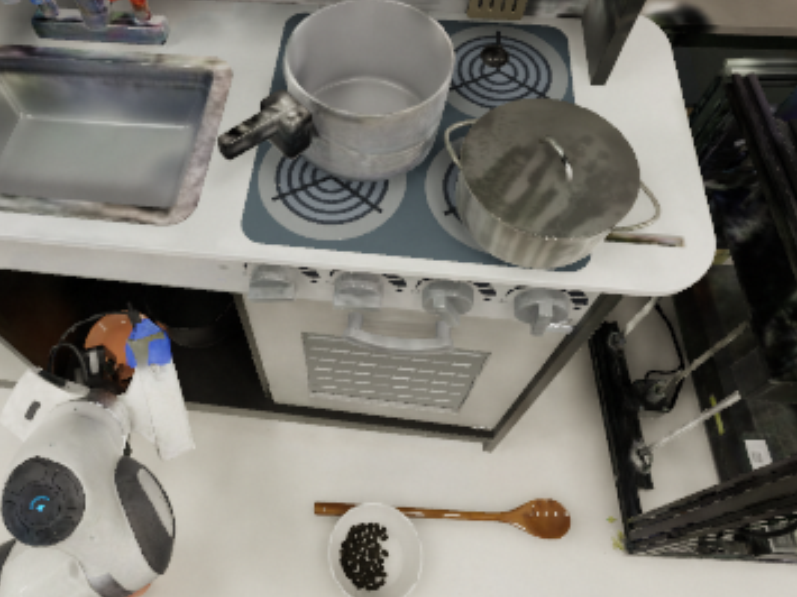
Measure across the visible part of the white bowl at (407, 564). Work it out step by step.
Real span ≈ 11.7 cm
Opposite edges: (328, 555), (422, 555)
Span in pixels = 422 - 328 = 94 px
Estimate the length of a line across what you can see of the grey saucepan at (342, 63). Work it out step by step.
Real span ≈ 13.5 cm
Opposite edges: (324, 172), (353, 0)
Span in pixels = √((353 - 324)² + (172 - 0)²) = 174 px
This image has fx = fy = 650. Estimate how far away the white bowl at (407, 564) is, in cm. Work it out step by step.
Depth = focal length × real span / span in pixels = 650 × 11.7 / 94 = 80.9 cm
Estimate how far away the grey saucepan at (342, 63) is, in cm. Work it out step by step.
Depth = focal length × real span / span in pixels = 650 × 13.5 / 174 = 50.4 cm
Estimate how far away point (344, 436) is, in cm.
91.9
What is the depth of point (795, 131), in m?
0.570
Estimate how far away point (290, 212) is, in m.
0.499
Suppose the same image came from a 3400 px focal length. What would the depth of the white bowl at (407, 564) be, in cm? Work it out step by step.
Depth = focal length × real span / span in pixels = 3400 × 11.7 / 94 = 423.2 cm
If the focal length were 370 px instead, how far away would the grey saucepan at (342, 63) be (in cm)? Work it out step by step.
Depth = focal length × real span / span in pixels = 370 × 13.5 / 174 = 28.7 cm
